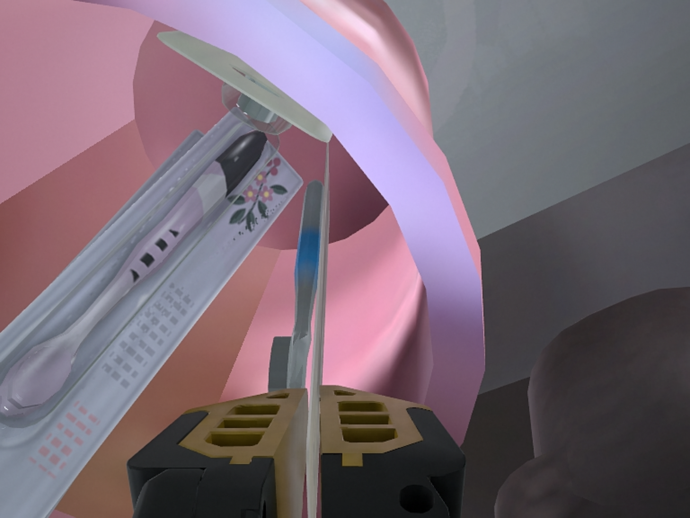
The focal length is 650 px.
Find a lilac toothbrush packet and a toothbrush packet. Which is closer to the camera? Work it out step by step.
Lilac toothbrush packet: at (155, 300), depth ≈ 28.7 cm
Toothbrush packet: at (286, 372), depth ≈ 19.0 cm
Comparison: 19.0 < 28.7
Answer: toothbrush packet
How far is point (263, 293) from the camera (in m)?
0.363
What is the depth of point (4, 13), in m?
0.195
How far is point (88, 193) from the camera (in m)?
0.330
